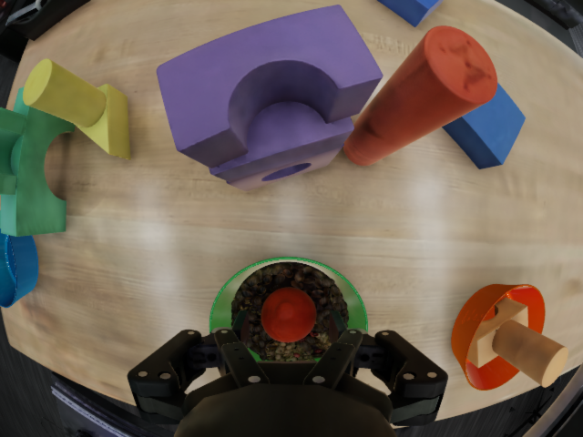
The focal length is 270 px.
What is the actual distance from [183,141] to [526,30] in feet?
1.641

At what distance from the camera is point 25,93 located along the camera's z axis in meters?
0.116

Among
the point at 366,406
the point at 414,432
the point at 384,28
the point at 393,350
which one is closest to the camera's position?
the point at 366,406

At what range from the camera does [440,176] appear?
0.760 feet

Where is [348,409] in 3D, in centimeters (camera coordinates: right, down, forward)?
(1.5, 5.0, 5.7)

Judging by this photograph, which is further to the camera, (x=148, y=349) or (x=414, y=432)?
(x=414, y=432)

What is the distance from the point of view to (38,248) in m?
0.233

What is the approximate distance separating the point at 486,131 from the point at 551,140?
177mm

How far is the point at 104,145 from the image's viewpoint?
19.1 cm

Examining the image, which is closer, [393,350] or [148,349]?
[393,350]

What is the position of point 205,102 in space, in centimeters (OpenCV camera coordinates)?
(-2.9, -3.9, 8.1)

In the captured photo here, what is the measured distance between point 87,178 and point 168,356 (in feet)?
0.752

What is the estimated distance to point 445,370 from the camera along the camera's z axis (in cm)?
23.8

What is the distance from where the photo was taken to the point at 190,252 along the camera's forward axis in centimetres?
23.3

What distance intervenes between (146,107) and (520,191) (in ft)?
1.383

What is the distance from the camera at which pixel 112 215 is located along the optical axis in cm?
23.2

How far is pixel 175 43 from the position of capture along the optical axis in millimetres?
227
